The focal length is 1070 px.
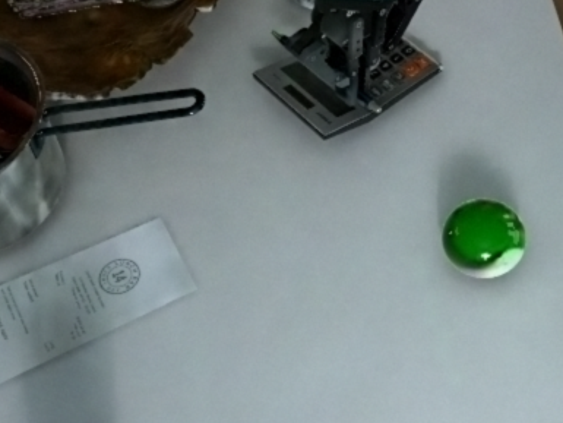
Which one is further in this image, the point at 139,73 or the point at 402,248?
the point at 139,73

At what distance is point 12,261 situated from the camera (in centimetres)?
91.2

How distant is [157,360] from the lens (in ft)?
2.776

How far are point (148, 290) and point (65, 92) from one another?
0.638 feet

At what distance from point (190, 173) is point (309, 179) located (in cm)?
10.5

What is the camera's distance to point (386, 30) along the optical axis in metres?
0.905

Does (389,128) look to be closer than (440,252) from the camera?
No

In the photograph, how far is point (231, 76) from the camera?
1.001 m

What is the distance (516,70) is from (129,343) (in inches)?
16.71

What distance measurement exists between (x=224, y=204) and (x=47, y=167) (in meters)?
0.149

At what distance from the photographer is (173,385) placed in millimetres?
833

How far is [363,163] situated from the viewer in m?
0.930

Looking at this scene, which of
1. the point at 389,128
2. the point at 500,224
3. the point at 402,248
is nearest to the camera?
the point at 500,224

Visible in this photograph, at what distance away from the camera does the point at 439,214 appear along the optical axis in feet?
2.930

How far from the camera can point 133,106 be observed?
3.257ft

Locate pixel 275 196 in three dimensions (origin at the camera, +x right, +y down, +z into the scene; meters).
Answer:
(-0.005, -0.013, 0.920)

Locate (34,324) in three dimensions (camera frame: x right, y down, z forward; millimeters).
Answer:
(-196, 89, 874)

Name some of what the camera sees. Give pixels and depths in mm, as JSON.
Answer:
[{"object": "green ball", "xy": [471, 245], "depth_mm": 820}]
